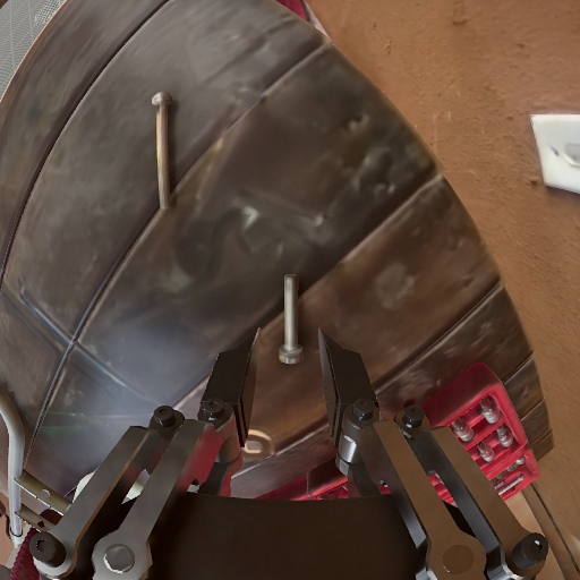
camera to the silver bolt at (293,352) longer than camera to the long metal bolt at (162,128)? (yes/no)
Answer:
Yes
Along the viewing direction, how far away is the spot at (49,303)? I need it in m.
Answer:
0.14 metres
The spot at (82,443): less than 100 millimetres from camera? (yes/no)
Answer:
No
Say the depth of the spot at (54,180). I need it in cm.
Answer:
11 centimetres
